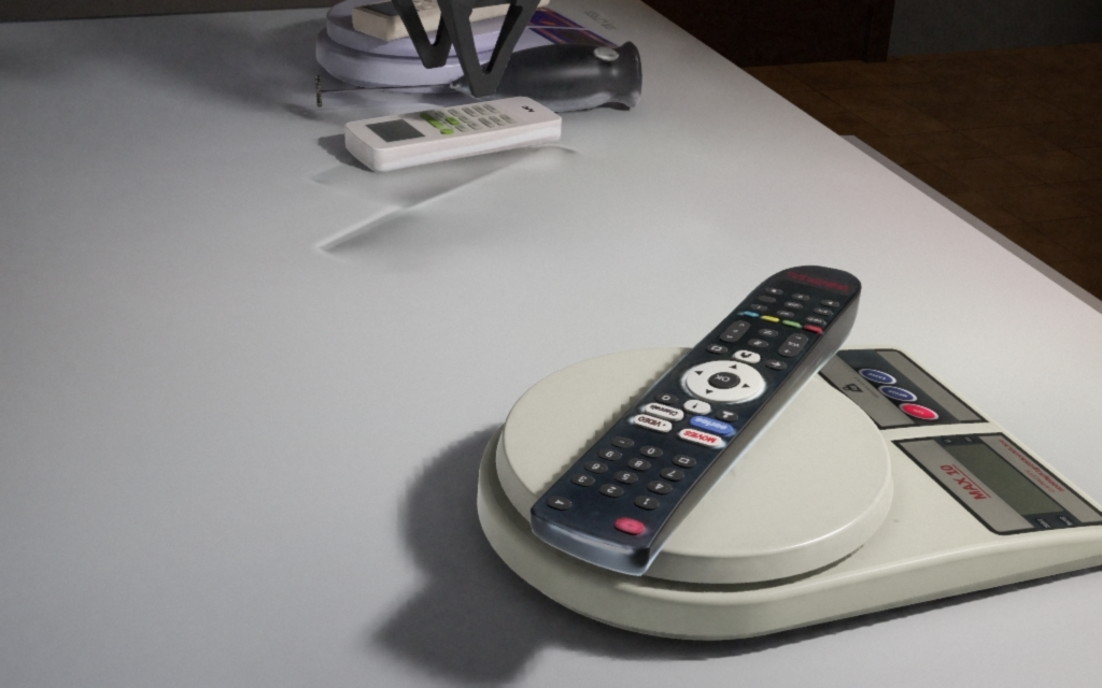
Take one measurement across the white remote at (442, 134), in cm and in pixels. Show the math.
Real span ≈ 14.3 cm
Edges: (347, 149), (560, 117)
Apparent span = √((560 − 347)² + (149 − 117)²) = 215 px
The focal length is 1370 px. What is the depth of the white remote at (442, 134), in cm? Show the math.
Depth = focal length × real span / apparent span = 1370 × 14.3 / 215 = 91.1 cm
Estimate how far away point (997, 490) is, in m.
0.518
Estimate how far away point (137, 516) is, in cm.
52.4
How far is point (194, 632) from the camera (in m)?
0.465
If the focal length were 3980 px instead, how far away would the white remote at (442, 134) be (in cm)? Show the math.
Depth = focal length × real span / apparent span = 3980 × 14.3 / 215 = 264.7 cm
